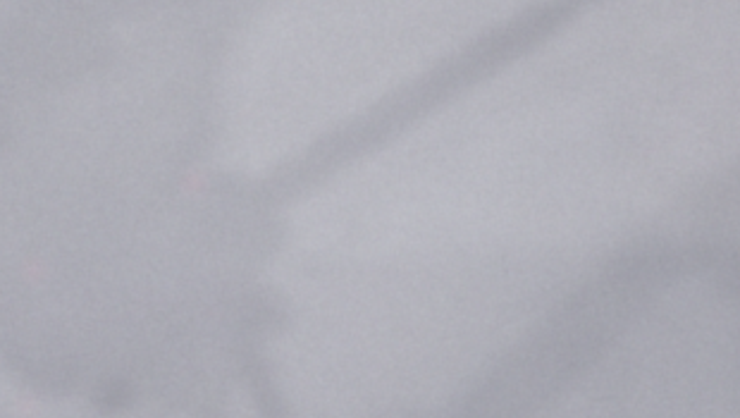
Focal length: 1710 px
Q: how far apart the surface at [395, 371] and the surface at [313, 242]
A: ~3.4 cm
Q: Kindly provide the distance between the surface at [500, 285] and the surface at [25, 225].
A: ~9.5 cm
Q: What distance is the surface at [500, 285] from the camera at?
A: ~32.1 cm
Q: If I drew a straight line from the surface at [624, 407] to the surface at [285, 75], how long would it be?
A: ~10.6 cm
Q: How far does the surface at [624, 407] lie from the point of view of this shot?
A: ~30.2 cm
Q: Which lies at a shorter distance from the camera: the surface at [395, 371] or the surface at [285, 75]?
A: the surface at [395, 371]
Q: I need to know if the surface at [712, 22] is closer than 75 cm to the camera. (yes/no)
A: yes
